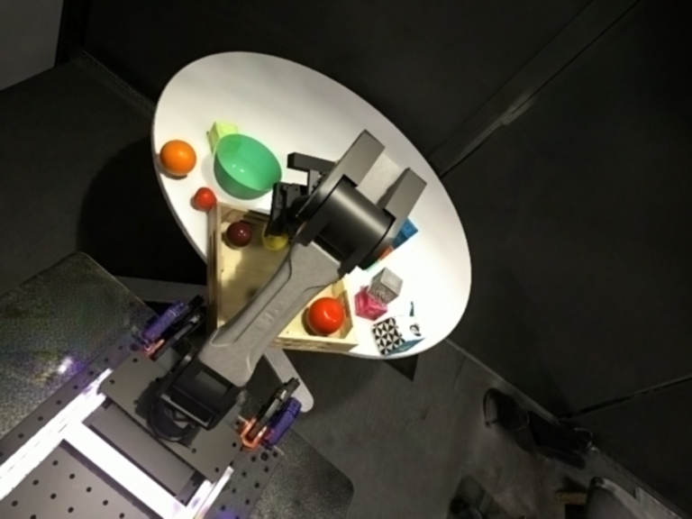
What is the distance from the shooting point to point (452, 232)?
145.9 cm

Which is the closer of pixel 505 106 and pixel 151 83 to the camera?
pixel 505 106

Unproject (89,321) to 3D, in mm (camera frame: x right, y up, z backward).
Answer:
(-373, -90, -642)

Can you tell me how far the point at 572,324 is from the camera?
2.013 m

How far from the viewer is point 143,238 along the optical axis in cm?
163.8

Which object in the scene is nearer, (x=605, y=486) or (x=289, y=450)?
(x=289, y=450)

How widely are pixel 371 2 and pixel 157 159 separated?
0.934 metres

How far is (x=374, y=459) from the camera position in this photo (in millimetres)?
1715

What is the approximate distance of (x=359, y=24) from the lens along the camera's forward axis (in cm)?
148.4

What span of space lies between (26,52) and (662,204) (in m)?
2.324

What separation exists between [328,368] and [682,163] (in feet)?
4.722

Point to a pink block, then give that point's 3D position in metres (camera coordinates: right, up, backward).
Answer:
[376,310], at (0.069, -0.116, -1.007)

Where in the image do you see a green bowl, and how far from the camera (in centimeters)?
(253, 170), 104.1 centimeters

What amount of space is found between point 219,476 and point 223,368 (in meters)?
0.189

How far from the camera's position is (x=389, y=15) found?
143.9 centimetres

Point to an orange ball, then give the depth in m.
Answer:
(184,159), 0.882 m

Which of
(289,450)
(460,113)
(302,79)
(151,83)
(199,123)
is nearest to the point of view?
(289,450)

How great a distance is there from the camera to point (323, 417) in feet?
5.524

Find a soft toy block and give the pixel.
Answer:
(395, 334)

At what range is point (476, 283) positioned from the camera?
2.006 meters

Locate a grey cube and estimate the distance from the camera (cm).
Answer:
[384,282], 97.0 cm

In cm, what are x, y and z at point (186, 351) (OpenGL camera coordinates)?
(-25.3, -14.6, -69.9)
